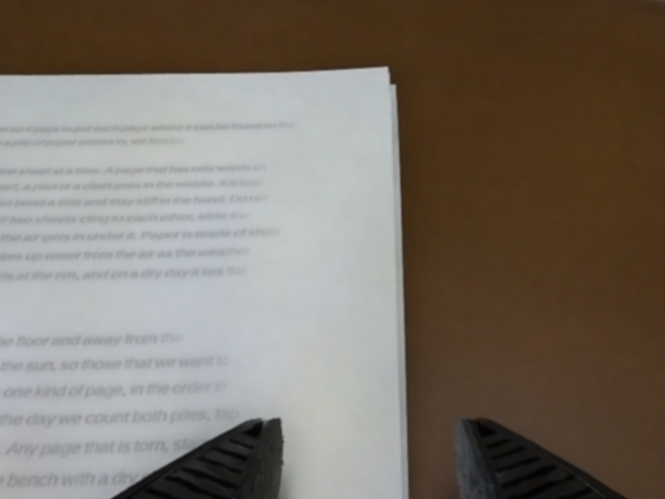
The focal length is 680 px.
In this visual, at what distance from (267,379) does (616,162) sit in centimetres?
12.7

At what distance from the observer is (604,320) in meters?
0.167

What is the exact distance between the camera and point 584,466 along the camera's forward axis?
0.472 feet

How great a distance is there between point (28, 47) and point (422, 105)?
0.501ft

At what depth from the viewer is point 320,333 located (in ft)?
0.520

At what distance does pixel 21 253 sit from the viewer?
179 millimetres

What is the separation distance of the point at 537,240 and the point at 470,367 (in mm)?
46

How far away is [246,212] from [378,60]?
94 mm

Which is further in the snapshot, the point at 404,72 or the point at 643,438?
the point at 404,72

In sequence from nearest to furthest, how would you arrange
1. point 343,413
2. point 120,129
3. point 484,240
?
1. point 343,413
2. point 484,240
3. point 120,129

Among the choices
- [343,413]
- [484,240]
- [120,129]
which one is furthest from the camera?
[120,129]

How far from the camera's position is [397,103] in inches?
8.96

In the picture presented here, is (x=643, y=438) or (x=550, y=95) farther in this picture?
(x=550, y=95)

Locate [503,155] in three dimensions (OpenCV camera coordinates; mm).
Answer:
(54, -29, 208)

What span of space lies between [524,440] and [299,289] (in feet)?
0.245

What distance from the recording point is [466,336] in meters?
0.166

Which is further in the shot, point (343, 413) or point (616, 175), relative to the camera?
point (616, 175)

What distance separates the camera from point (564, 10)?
0.864 feet

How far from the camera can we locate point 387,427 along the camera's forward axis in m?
0.143

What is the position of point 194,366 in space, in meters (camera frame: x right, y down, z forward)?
(-0.030, 0.026, 0.155)

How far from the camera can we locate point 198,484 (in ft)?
0.318

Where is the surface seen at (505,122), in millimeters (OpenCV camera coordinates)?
(57, -42, 218)
